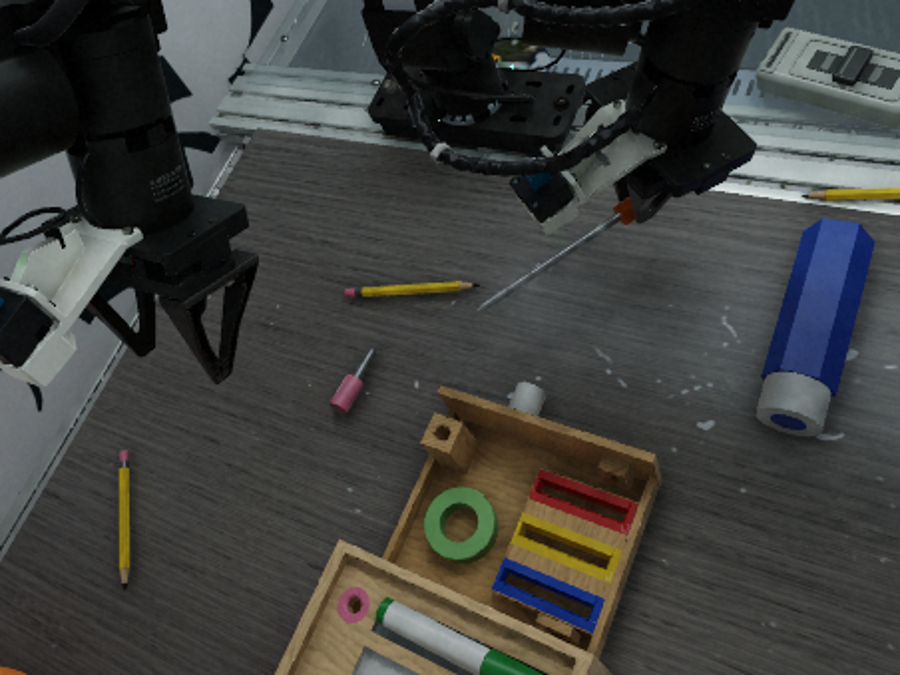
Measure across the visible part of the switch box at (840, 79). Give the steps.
Actual span ≈ 5.2 cm
Edges: (832, 111), (851, 42)
Span in the image = √((851 − 832)² + (111 − 42)²) = 72 px
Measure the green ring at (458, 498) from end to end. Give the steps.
Actual span ≈ 5.1 cm
Edges: (461, 487), (461, 562)
Span in the image = 562 − 487 = 75 px
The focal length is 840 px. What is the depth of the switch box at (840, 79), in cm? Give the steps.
Depth = focal length × actual span / span in the image = 840 × 5.2 / 72 = 60.7 cm
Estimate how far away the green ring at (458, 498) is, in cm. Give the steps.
Depth = focal length × actual span / span in the image = 840 × 5.1 / 75 = 57.1 cm
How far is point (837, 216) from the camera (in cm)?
62.0
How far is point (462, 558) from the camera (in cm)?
56.0
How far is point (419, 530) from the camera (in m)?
0.59
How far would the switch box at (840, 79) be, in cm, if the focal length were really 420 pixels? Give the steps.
Depth = focal length × actual span / span in the image = 420 × 5.2 / 72 = 30.3 cm
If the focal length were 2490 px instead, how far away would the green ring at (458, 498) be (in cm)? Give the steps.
Depth = focal length × actual span / span in the image = 2490 × 5.1 / 75 = 169.3 cm
